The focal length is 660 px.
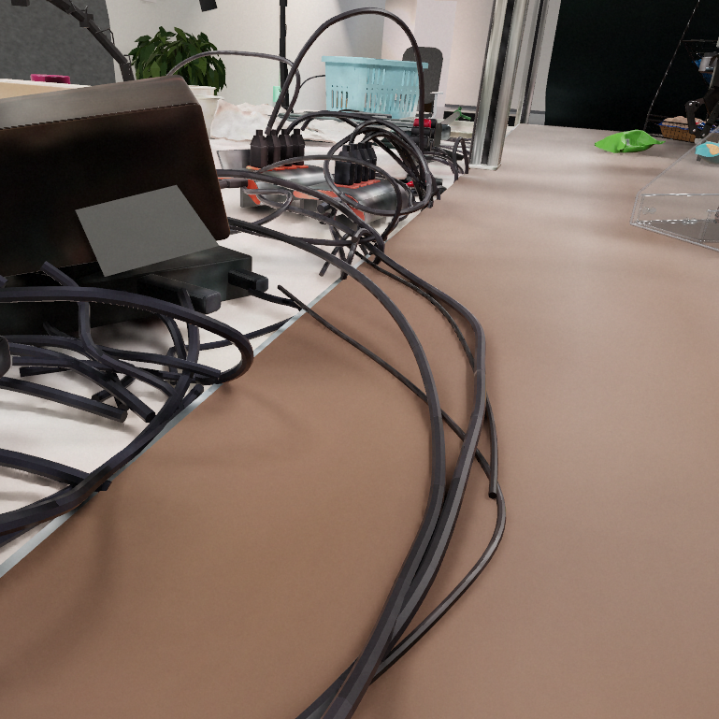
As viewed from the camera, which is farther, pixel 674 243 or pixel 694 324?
pixel 674 243

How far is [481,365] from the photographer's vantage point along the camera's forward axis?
28.0cm

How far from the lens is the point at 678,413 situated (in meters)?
0.269

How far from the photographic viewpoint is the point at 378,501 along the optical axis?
19.8 centimetres

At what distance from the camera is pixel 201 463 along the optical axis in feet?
0.687

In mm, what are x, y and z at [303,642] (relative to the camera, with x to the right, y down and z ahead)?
(-13, 64, 147)

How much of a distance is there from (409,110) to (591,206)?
4.333ft

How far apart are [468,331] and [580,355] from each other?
0.055 m

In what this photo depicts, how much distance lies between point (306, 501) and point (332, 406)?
0.204ft

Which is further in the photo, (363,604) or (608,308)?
(608,308)

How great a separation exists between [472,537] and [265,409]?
95mm

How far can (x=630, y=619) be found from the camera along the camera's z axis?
16.3cm

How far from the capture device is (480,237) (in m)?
0.539

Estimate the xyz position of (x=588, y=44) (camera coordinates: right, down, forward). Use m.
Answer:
(0.662, -0.913, 1.935)

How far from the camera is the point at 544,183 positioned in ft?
2.808

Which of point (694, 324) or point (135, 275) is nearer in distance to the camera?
point (135, 275)

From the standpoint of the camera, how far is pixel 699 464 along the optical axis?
234 millimetres

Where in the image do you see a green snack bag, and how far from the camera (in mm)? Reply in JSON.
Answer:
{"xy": [611, 144], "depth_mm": 1321}
